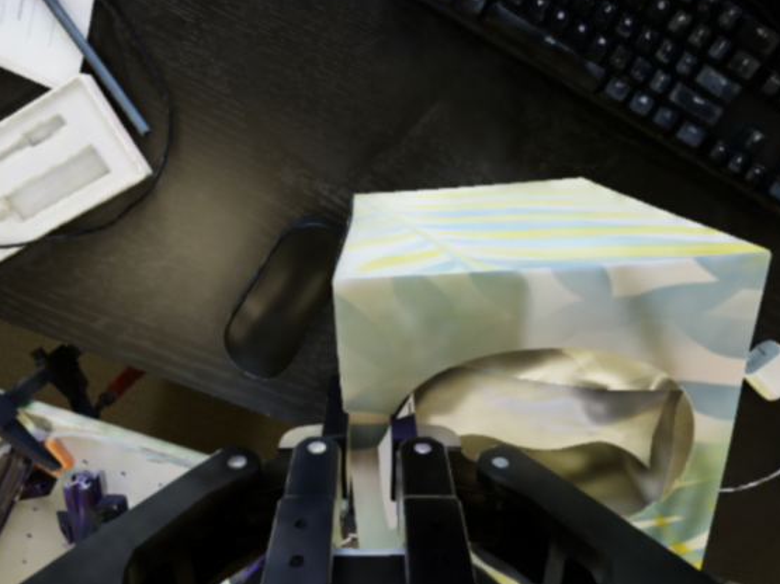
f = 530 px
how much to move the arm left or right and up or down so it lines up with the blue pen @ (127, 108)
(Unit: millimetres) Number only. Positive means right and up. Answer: [-206, +86]
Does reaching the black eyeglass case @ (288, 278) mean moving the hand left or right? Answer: left
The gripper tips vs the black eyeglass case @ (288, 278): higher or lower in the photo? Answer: lower
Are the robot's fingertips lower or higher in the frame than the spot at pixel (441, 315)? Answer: lower
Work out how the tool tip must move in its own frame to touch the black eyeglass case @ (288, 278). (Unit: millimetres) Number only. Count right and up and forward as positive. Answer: [-72, -52, +293]
